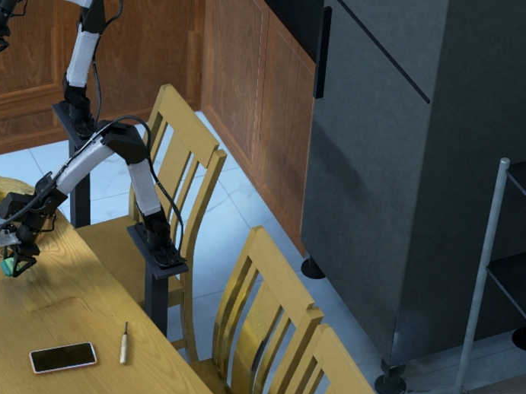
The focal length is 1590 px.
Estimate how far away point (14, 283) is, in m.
4.294
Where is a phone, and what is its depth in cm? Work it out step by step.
Location: (85, 356)
Edge pixels: (31, 363), (95, 353)
Size in pixels = sqrt((95 - 31)**2 + (363 - 353)**2) = 65 px
Physical size ~ 16.5 cm
Depth = focal length * physical size / size in pixels = 1590 * 16.5 / 65 = 403.6 cm
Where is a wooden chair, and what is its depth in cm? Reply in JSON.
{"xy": [166, 103], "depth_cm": 475.4}
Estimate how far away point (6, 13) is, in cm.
450.8
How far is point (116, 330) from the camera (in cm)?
417.5
